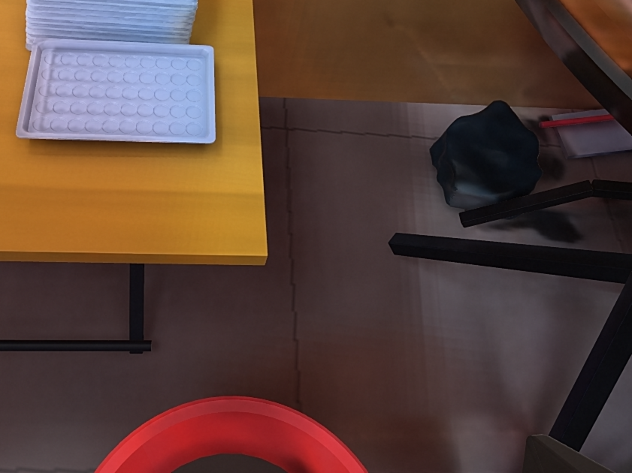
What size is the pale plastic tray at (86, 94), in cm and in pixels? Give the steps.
Physical size ≈ 14.5 cm
Opposite edges: (24, 87), (214, 93)
Apparent size = sqrt((214 - 24)^2 + (93 - 87)^2) = 190 px
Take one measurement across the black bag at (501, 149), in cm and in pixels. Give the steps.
Physical size ≈ 18.8 cm
Opposite edges: (435, 167), (539, 140)
Apparent size = sqrt((539 - 435)^2 + (167 - 140)^2) = 107 px
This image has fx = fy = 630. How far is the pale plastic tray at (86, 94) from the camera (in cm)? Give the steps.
Depth = focal length * physical size / apparent size = 630 * 14.5 / 190 = 48.1 cm
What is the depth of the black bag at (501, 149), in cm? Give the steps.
Depth = focal length * physical size / apparent size = 630 * 18.8 / 107 = 110.7 cm
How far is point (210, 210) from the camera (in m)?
0.460
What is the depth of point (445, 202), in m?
1.134
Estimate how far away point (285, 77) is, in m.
1.181
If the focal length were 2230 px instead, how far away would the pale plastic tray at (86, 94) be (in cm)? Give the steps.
Depth = focal length * physical size / apparent size = 2230 * 14.5 / 190 = 170.2 cm
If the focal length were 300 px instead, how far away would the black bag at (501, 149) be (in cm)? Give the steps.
Depth = focal length * physical size / apparent size = 300 * 18.8 / 107 = 52.7 cm
